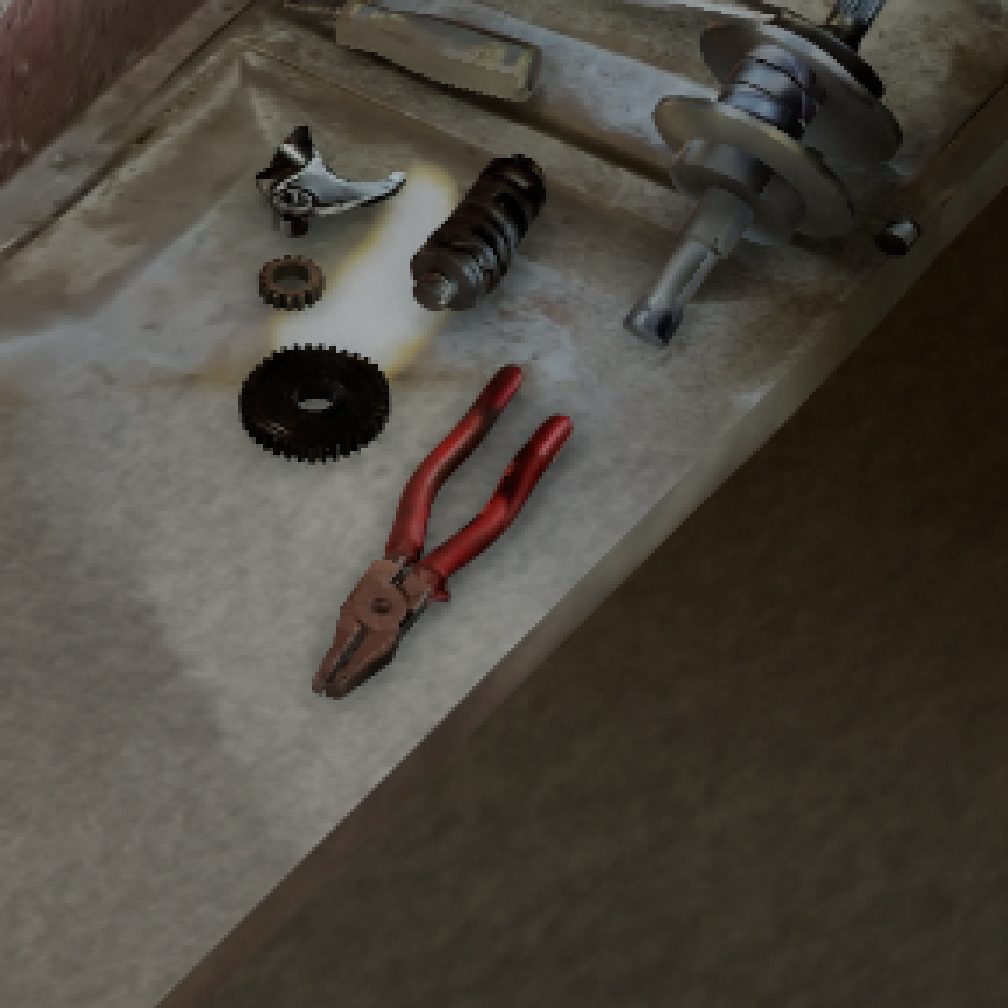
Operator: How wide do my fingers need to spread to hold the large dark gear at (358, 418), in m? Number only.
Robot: 0.08
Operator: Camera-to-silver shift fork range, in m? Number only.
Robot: 3.00
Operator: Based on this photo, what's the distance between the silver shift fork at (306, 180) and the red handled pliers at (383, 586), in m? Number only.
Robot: 0.29
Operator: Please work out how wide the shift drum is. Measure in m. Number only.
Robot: 0.04
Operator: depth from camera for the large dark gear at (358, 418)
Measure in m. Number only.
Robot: 2.88
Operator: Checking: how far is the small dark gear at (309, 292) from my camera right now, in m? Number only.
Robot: 2.95
